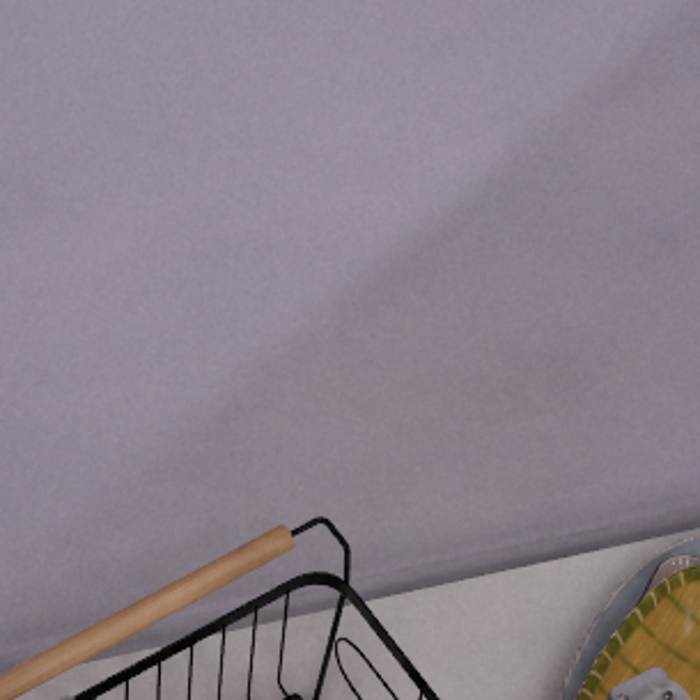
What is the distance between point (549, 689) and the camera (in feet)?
9.131

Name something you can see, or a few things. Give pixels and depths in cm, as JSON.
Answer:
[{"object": "black wire dish rack", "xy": [129, 616], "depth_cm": 255.6}]

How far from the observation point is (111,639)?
100.38 inches

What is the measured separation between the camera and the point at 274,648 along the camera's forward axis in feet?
9.144

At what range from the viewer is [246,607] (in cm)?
262.1

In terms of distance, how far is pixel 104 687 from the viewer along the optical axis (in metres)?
2.582
